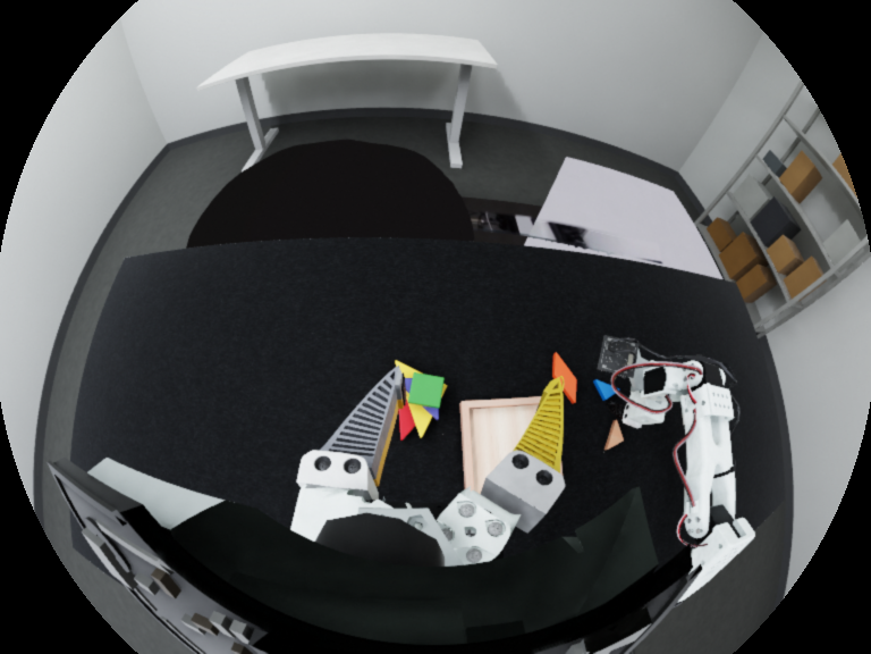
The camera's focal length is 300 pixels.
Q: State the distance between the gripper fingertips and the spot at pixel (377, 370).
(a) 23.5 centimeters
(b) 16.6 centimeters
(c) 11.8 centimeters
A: a
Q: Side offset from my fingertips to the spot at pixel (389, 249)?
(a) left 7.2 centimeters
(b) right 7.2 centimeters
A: a
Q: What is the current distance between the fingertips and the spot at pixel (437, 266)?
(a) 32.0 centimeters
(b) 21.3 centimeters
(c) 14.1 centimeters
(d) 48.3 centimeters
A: a
